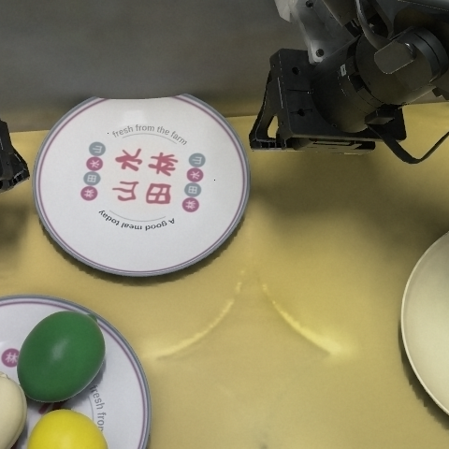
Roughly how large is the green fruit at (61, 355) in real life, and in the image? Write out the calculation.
Actual span ≈ 6.6 cm
Edge pixels: (61, 311), (61, 401)
Span in the image = 401 − 311 = 90 px
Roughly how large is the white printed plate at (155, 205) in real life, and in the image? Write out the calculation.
Actual span ≈ 17.9 cm
Edge pixels: (32, 189), (250, 182)
Span in the image = √((250 − 32)² + (189 − 182)²) = 218 px
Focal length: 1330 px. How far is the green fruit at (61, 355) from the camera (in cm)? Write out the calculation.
Depth = focal length × actual span ÷ span in the image = 1330 × 6.6 ÷ 90 = 97.5 cm
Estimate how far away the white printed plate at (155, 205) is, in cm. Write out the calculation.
Depth = focal length × actual span ÷ span in the image = 1330 × 17.9 ÷ 218 = 109.2 cm
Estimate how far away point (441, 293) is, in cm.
105.2
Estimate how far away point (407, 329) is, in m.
1.021
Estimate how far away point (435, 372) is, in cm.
101.9
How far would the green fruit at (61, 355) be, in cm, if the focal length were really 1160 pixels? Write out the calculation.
Depth = focal length × actual span ÷ span in the image = 1160 × 6.6 ÷ 90 = 85.1 cm
